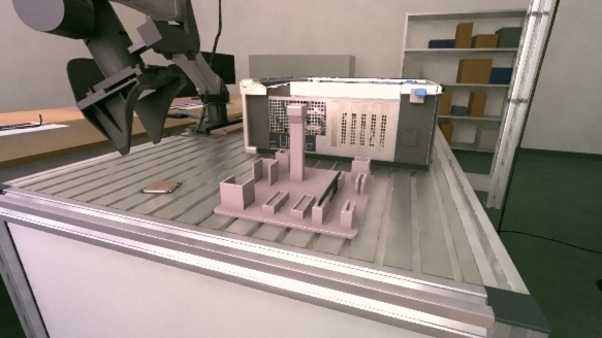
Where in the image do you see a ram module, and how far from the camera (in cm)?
(334, 187), 44.0 cm

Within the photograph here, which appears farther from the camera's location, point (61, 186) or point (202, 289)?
point (61, 186)

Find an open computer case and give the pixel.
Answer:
(386, 107)

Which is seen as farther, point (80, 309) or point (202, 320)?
point (80, 309)

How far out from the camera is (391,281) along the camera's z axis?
29.1 cm

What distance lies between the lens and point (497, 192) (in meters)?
0.628

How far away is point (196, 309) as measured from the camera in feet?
1.317

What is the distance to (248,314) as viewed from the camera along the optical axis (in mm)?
368

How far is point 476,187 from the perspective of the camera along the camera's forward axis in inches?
24.88

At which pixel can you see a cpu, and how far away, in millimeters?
(173, 187), 493 millimeters

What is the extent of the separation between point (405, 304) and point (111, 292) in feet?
1.483

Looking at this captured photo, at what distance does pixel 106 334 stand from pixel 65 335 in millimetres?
132

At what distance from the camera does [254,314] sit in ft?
1.194

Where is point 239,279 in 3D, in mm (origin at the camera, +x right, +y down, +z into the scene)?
(-71, 127, 329)

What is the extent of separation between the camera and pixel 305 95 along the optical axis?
0.597 metres

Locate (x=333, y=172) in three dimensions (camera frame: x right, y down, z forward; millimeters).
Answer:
(64, 7, 555)

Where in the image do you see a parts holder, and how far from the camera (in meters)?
(289, 203), 0.428 meters

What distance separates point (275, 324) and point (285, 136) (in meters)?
0.393

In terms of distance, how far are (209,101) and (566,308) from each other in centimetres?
178.3

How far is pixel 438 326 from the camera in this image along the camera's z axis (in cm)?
25.9

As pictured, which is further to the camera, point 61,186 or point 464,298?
point 61,186
